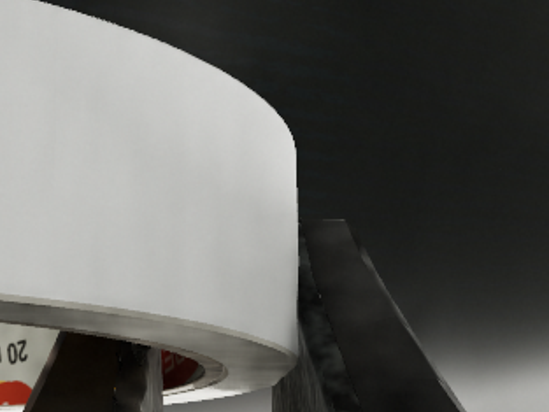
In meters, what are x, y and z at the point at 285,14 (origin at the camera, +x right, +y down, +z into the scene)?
(0.002, -0.036, 0.244)

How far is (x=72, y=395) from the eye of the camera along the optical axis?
8.9cm

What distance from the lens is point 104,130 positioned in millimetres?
76

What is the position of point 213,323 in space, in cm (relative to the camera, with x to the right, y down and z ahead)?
(-0.4, 0.8, 8.2)

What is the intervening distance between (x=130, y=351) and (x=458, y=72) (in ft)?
0.695

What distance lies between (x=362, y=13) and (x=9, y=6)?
19.3cm

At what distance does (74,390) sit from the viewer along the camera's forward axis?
0.089 m

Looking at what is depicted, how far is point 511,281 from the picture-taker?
1.130 feet

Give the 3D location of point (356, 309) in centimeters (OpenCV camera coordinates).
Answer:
(0.6, 0.8, 9.9)

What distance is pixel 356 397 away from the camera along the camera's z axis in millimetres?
90

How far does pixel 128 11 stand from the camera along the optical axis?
0.705 ft

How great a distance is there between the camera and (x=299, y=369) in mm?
100

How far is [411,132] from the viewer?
0.288 m

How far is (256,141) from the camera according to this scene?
0.299 ft
